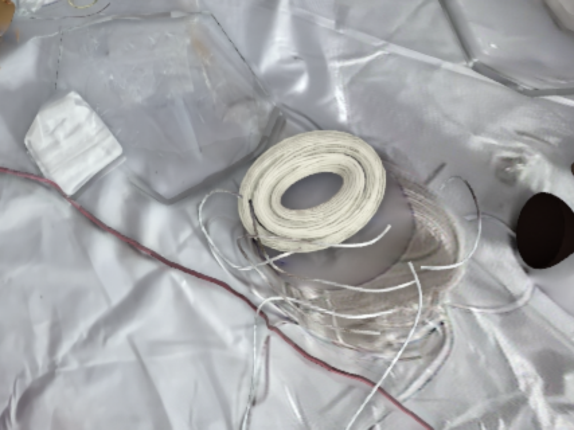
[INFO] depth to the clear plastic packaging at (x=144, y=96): 2.72 m
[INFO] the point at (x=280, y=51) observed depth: 2.77 m
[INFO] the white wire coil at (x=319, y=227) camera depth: 2.60 m
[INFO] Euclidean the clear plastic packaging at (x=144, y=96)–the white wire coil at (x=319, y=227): 0.32 m
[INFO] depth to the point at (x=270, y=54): 2.76 m
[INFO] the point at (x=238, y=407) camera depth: 2.56 m
